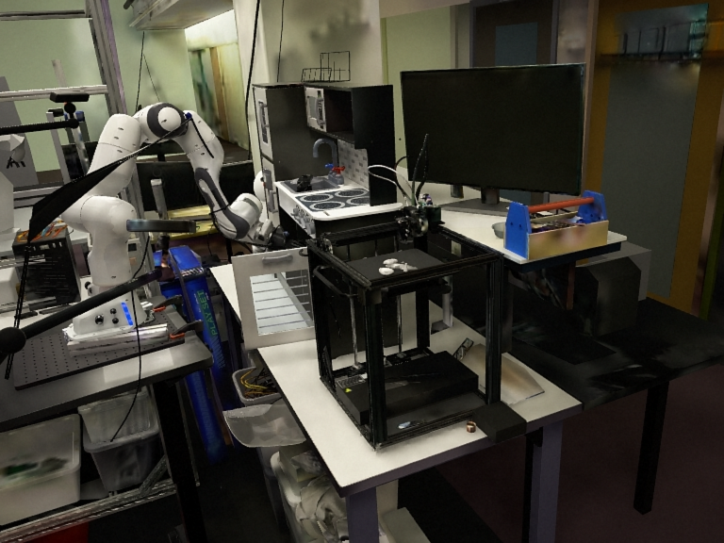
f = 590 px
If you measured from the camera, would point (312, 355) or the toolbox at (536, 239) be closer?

The nearer one is the toolbox at (536, 239).

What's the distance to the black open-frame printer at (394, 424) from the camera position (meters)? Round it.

It's roughly 1.6 m from the lens.

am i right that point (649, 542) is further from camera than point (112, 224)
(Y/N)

Y

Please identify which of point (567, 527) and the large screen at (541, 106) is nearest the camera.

the large screen at (541, 106)

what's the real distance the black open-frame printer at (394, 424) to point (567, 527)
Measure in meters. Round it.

~1.3 m

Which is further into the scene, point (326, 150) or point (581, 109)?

My answer is point (326, 150).

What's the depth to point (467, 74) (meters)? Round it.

Depth: 1.8 m.

